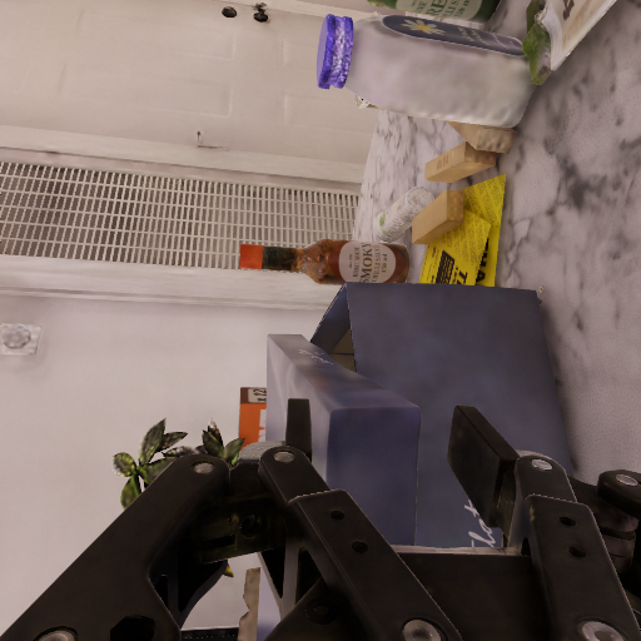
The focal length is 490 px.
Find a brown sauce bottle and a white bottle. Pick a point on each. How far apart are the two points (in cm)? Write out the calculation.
Brown sauce bottle: pixel (357, 258), depth ~ 50.3 cm
White bottle: pixel (408, 53), depth ~ 28.4 cm
Difference in the image plane ~ 9.3 cm
Depth difference = 50.3 - 28.4 = 21.9 cm
Distance = sqrt(difference in the image plane**2 + depth difference**2) = sqrt(9.3**2 + 21.9**2) = 23.8 cm
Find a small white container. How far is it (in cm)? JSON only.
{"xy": [410, 208], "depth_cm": 45.4}
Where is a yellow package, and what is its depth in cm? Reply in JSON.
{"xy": [461, 267], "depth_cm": 38.9}
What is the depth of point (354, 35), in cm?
29.3
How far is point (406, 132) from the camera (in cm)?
55.0
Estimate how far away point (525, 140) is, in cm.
32.1
